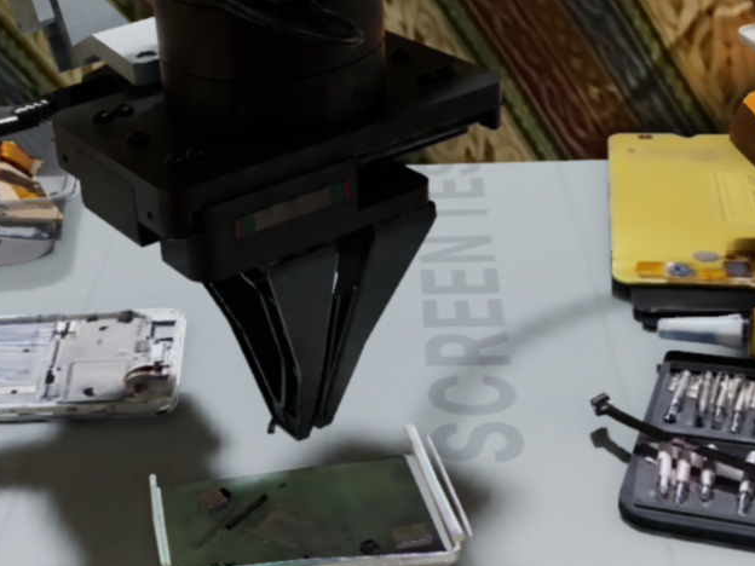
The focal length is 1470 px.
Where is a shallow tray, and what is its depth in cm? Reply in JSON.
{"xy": [349, 506], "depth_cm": 43.9}
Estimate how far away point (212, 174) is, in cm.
34.3
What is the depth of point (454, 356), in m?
0.514
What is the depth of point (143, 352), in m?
0.526
